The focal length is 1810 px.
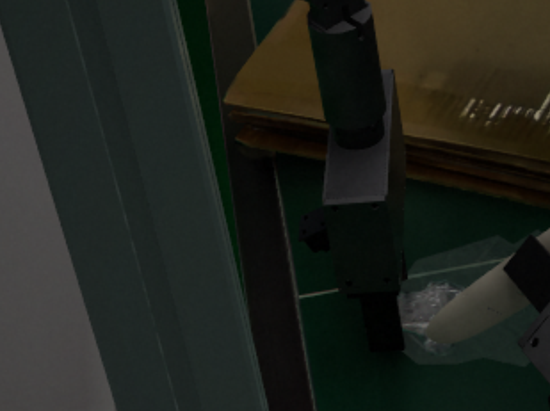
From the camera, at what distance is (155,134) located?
1.492 ft

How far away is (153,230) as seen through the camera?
18.87 inches

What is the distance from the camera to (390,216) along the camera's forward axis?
48.01 inches

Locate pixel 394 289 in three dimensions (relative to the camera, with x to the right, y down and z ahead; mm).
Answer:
(83, 58, 1253)

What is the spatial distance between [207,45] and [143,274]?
4.003 ft

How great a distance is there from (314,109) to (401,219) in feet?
0.778

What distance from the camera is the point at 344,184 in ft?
4.008

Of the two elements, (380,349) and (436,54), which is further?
(436,54)

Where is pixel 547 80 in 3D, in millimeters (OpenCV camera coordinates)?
(224, -102, 1486)

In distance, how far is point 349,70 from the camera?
120.0 cm

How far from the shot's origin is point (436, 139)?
1451 mm

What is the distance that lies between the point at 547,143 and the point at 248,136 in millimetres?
274

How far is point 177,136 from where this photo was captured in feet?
1.495

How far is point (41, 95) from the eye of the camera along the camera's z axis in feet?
1.458

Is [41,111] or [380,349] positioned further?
[380,349]

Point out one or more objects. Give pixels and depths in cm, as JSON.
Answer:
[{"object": "white thermometer shell", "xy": [481, 310], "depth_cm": 106.7}, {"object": "stacked cardboard sheet", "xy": [415, 175], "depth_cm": 148.3}]

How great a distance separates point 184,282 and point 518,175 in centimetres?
98.0

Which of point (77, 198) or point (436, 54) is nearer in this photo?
point (77, 198)
